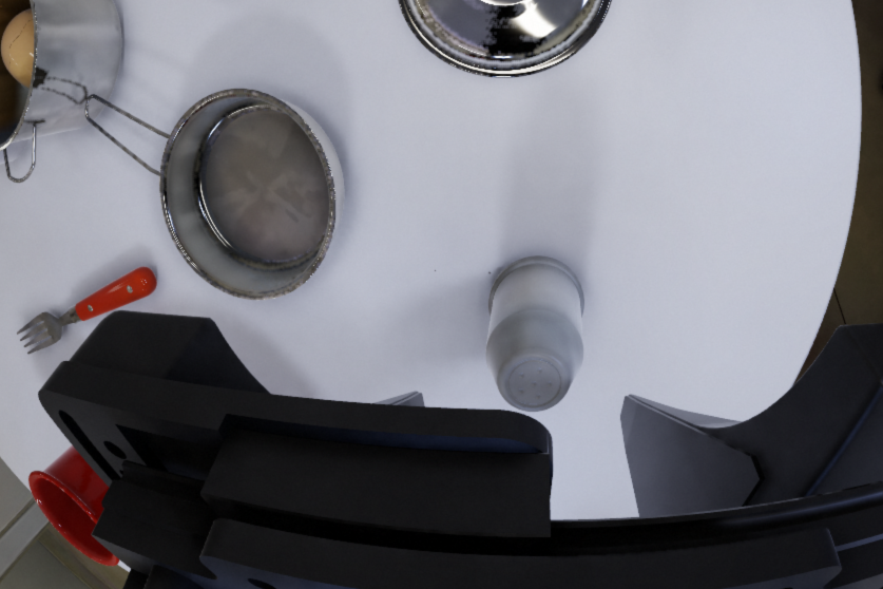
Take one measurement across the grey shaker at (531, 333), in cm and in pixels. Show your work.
Real size ≈ 3.5 cm
Opposite edges: (488, 333), (582, 333)
Size in pixels = 582 - 488 = 94 px
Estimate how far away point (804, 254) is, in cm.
22.2
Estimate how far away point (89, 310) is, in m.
0.247
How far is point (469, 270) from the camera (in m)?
0.235
